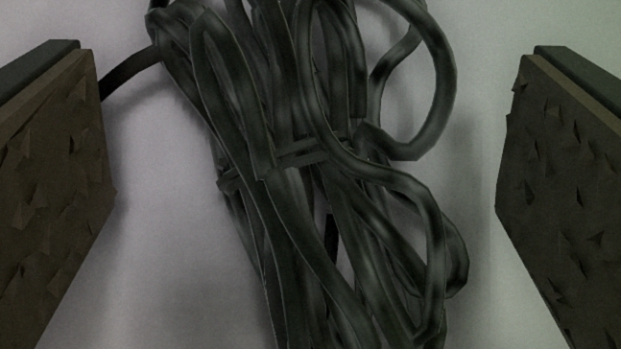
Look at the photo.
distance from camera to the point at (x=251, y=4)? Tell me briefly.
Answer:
I'd estimate 8.6 centimeters.
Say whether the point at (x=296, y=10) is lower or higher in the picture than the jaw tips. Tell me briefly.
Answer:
The point at (x=296, y=10) is higher in the picture.
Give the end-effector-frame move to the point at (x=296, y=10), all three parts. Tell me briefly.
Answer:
0.1 centimeters to the left, 1.5 centimeters up and 1.3 centimeters forward.
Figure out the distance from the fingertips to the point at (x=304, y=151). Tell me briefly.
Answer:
About 1.0 centimeters.
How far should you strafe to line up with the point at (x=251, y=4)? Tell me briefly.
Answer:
Around 0.8 centimeters to the left.
